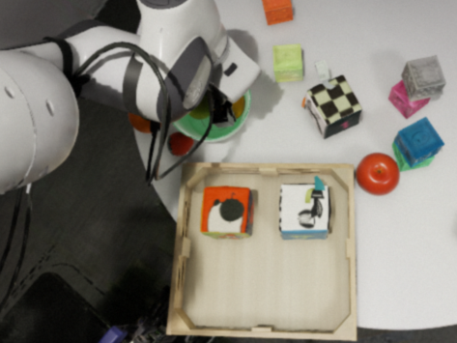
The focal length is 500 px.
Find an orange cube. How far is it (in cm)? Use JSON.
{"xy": [279, 7], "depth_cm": 98.1}
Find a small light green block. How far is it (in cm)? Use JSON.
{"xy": [291, 70], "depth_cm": 94.2}
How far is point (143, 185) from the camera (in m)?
1.699
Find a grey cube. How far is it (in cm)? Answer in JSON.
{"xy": [419, 72], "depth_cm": 85.8}
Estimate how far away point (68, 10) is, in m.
1.774
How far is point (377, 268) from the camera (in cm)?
85.7
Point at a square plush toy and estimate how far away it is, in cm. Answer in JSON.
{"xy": [305, 214], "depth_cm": 81.1}
